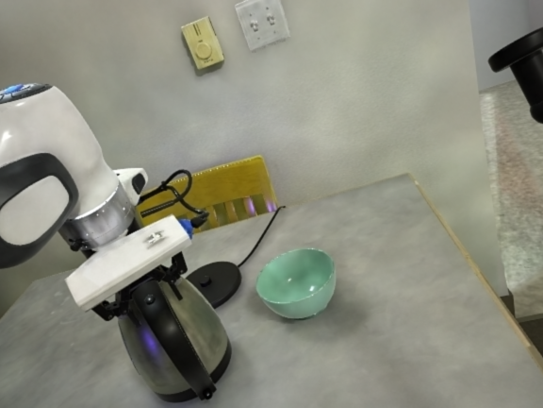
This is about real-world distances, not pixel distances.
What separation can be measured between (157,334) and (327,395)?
0.258 m

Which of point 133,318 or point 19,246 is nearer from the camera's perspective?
point 19,246

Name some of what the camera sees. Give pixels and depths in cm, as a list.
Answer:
- mint green bowl [290, 275]: 79.5 cm

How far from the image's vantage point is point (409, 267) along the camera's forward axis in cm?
74.5

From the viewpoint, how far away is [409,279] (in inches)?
28.35

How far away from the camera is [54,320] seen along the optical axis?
1007 mm

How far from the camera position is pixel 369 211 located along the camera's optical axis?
0.955m

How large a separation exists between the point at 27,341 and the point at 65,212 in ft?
2.606

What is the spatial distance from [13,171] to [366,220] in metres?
0.740

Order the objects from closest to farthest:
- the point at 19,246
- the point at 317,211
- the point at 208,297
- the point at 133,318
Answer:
the point at 19,246, the point at 133,318, the point at 208,297, the point at 317,211

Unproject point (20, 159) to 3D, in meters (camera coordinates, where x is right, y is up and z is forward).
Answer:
(-0.222, 0.039, 0.344)

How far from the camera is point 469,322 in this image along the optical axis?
60.3 cm

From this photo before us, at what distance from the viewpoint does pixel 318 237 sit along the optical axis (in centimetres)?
93.0

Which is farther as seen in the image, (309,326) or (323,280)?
(323,280)

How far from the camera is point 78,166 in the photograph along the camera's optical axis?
0.392m

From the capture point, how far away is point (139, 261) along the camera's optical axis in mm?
417

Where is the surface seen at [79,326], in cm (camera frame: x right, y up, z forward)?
(-46.4, -29.5, 94.4)

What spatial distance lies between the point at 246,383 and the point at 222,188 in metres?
0.635
